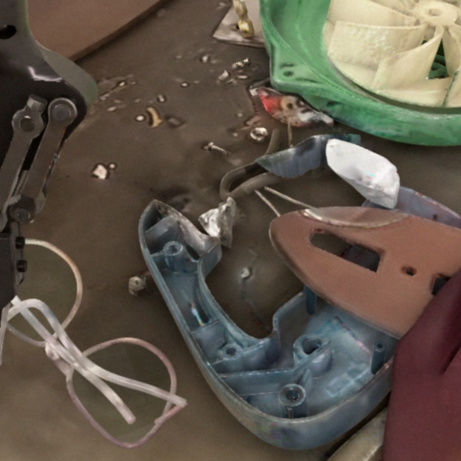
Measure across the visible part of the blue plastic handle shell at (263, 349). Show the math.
Real size: about 12.1 cm
Endpoints: (158, 287), (369, 412)
Apparent size = sqrt((369 - 158)^2 + (412 - 287)^2) = 245 px
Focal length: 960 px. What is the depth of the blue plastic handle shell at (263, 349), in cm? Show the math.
Depth = focal length * real size / apparent size = 960 * 12.1 / 245 = 47.4 cm
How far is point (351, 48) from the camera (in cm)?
56.5
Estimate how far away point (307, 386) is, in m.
0.448
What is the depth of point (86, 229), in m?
0.527
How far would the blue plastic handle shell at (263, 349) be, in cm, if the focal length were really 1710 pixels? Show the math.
Depth = focal length * real size / apparent size = 1710 * 12.1 / 245 = 84.5 cm
